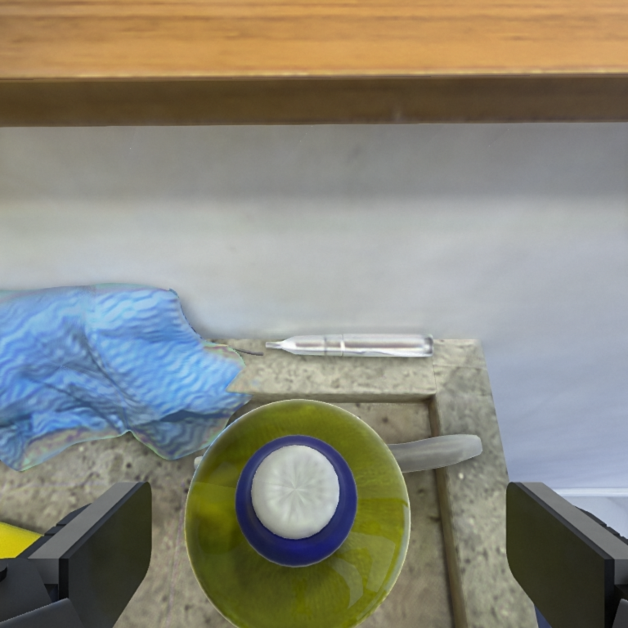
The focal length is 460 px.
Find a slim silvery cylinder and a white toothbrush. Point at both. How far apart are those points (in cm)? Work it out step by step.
Slim silvery cylinder: at (410, 341), depth ~ 30.3 cm
White toothbrush: at (434, 449), depth ~ 27.7 cm
Difference in the image plane ~ 6.4 cm
Depth difference = 30.3 - 27.7 = 2.6 cm
Total distance = sqrt(difference in the image plane**2 + depth difference**2) = sqrt(6.4**2 + 2.6**2) = 6.9 cm
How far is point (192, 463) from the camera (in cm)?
30.0
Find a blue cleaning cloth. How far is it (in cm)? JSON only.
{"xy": [85, 365], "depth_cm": 27.3}
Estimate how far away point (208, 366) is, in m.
0.300
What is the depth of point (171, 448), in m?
0.300
